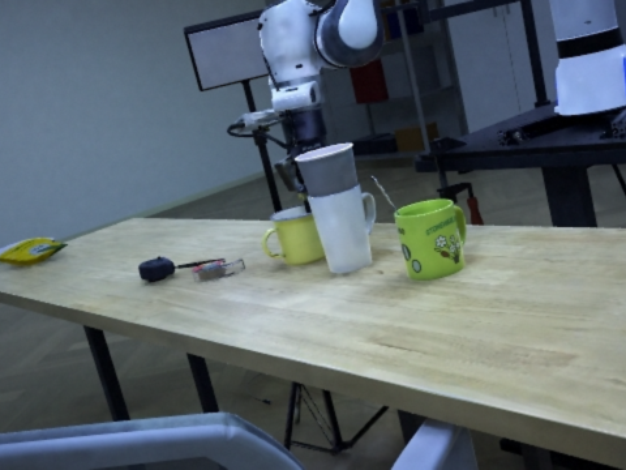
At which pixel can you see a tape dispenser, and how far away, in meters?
(221, 265), 1.428 meters

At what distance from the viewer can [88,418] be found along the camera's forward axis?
276.6 centimetres

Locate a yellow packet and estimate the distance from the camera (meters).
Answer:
[22, 250], 2.007 meters

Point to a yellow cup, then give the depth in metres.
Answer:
(288, 229), 1.353 metres

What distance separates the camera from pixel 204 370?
2003 mm

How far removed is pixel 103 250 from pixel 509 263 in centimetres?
113.8

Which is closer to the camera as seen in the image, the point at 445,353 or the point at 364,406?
the point at 445,353

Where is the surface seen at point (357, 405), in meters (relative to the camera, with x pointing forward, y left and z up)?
(2.366, -0.132, -0.498)

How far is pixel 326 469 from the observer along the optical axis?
2.052 meters

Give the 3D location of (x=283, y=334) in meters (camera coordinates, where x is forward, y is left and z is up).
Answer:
(1.052, 0.038, -0.130)

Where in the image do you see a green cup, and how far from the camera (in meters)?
(437, 231), 1.110 meters

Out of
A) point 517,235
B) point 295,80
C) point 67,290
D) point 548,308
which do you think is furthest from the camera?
point 67,290

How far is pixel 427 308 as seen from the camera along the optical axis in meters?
1.019

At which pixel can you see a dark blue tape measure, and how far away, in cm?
(163, 269), 149.3 cm

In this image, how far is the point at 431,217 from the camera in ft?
3.624

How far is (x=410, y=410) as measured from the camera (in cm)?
81.9

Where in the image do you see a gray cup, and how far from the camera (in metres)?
(329,166), 1.211 metres

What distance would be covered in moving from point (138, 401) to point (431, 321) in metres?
2.034

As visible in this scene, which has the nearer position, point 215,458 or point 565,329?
point 215,458

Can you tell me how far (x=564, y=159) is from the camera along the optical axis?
1.432 meters

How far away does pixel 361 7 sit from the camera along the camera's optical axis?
1263 millimetres

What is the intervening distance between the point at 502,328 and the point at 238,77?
114.2 centimetres

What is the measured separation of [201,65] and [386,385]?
117.5 centimetres
